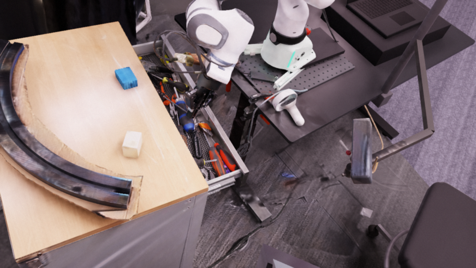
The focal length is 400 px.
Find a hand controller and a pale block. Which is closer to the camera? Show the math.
Hand controller: at (293, 110), depth ≈ 140.9 cm
Pale block: at (130, 147), depth ≈ 101.9 cm
Depths: 101.9 < 140.9
Closer to the camera: pale block
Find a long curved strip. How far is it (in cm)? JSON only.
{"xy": [73, 184], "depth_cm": 89.5}
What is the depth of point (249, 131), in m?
1.53
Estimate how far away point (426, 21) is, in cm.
134.3
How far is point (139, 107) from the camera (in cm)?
116.4
